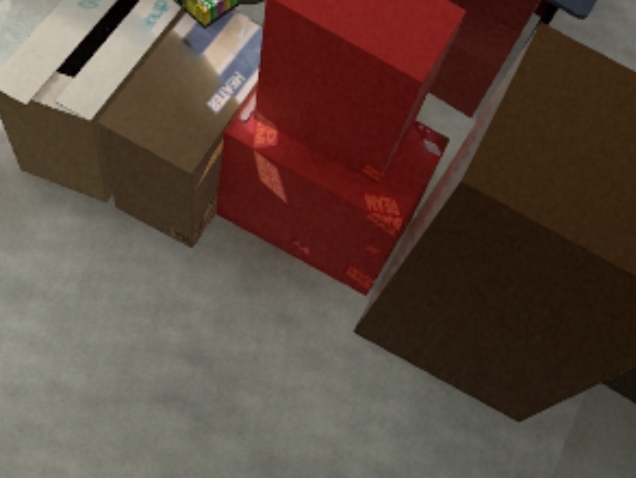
### I'd like the distance from the camera to the brown cardboard box @ 159,172.
(1) 12.2 ft
(2) 7.2 ft
2

### Find the depth of the tall brown carton @ 587,181.
(1) 22.8 ft
(2) 8.4 ft
(3) 5.1 ft
(4) 13.8 ft
3

### distance camera the spot at 380,300
(1) 3.6 ft
(2) 7.3 ft
(3) 1.7 ft
2

### In this image, is the spot at 430,255 over 10 ft away from the camera?
(1) Yes
(2) No
2

